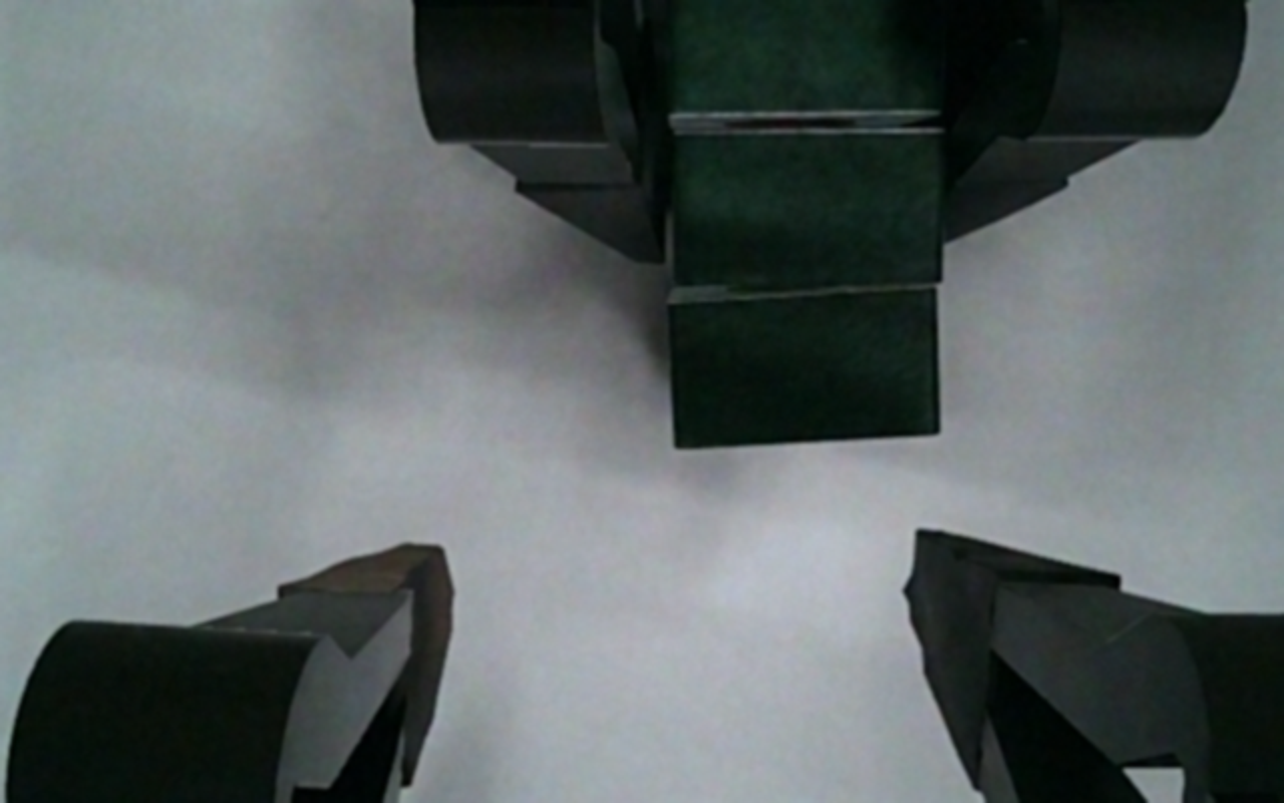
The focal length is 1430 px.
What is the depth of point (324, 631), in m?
0.132
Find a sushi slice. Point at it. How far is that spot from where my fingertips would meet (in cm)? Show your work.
Where the fingertips would meet: at (677, 582), depth ≈ 18.2 cm
Sushi slice: at (801, 348), depth ≈ 19.1 cm
Forward = object depth - fingertip depth = 19.1 - 18.2 = 0.9 cm
Right of the fingertips ≈ 1.7 cm
Down from the fingertips ≈ -3.0 cm
Distance = √(forward² + right² + down²) = √(0.9² + 1.7² + (-3.0)²) = 3.6 cm
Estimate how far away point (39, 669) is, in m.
0.104
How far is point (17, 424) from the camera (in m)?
0.241
